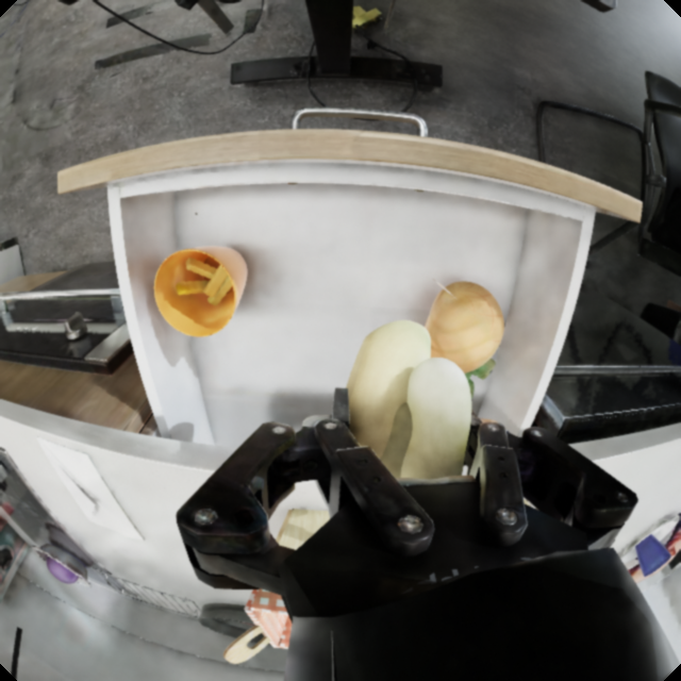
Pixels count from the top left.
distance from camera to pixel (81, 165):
15 centimeters
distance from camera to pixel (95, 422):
28 centimeters
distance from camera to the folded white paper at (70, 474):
25 centimeters
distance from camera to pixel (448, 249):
31 centimeters
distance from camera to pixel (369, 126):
82 centimeters
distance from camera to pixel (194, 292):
28 centimeters
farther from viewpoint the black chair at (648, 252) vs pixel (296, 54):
pixel (296, 54)
